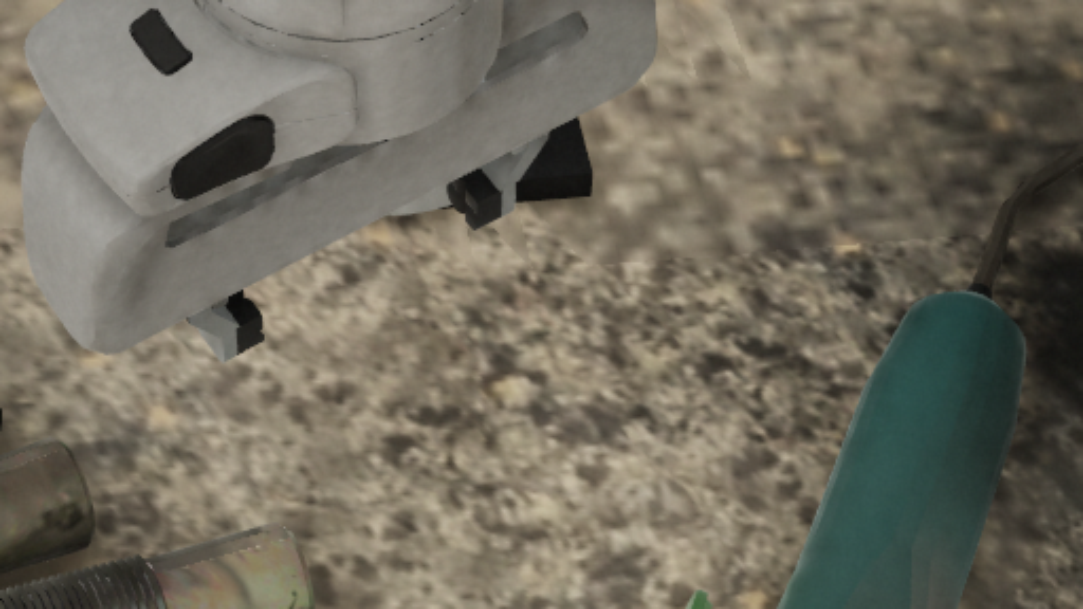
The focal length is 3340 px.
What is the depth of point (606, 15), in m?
0.987
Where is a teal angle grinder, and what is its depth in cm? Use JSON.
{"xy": [859, 555], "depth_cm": 123.3}
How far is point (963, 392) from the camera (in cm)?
130.1
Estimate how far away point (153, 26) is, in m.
0.902
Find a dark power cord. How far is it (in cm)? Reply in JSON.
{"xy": [1058, 165], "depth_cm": 146.6}
